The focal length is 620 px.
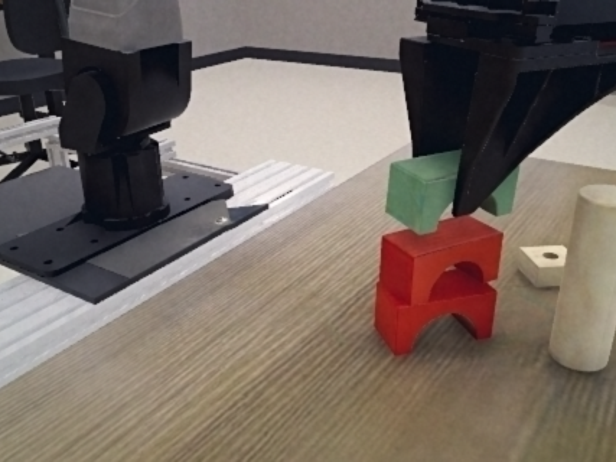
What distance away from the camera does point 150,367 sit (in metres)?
0.32

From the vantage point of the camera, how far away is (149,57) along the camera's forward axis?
0.44m

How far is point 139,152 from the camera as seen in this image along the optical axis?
1.521 ft

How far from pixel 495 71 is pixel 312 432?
0.18 meters

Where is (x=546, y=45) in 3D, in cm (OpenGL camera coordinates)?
(9.8, 7.7, -26.0)

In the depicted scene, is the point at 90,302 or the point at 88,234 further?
the point at 88,234

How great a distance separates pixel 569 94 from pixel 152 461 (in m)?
0.26

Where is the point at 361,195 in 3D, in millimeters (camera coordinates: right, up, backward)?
(47, 31, -544)

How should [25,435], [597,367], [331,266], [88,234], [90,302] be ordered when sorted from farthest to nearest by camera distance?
1. [88,234]
2. [331,266]
3. [90,302]
4. [597,367]
5. [25,435]

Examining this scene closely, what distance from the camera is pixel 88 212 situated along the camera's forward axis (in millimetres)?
485

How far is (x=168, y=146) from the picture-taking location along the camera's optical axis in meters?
0.72

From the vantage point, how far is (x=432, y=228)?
0.31 m

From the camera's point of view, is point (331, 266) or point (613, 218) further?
point (331, 266)

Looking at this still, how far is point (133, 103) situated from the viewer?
417 mm

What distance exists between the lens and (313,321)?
14.31 inches

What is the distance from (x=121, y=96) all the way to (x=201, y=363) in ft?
0.64

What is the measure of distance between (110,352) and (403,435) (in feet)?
0.53
